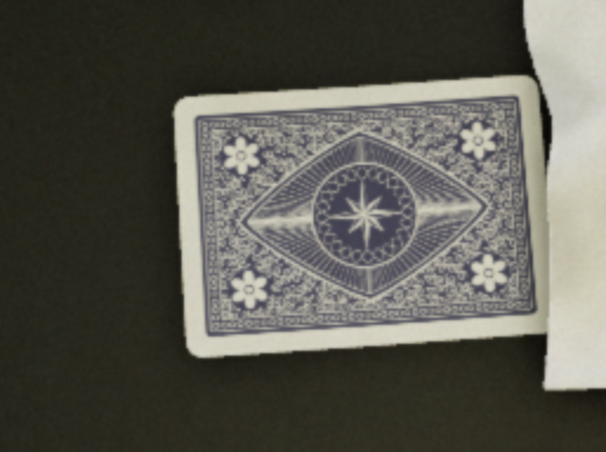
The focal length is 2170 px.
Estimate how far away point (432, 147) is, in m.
0.523
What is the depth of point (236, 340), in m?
0.512
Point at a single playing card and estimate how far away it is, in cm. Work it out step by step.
Position in the image: (326, 248)
Opposite edges: (355, 87), (372, 345)
Size in the image = sqrt((372 - 355)**2 + (345 - 87)**2) = 259 px
True size ~ 6.3 cm
Depth = focal length * true size / size in the image = 2170 * 6.3 / 259 = 52.8 cm
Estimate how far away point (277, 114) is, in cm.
52.3
